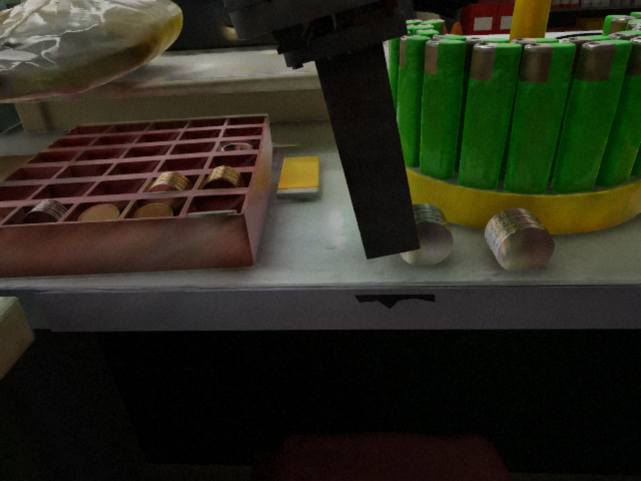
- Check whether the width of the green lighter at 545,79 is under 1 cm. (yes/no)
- No
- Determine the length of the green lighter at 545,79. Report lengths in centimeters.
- I'd guess 6.8 cm.
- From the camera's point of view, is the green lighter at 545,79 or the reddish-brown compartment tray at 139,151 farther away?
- That's the reddish-brown compartment tray.
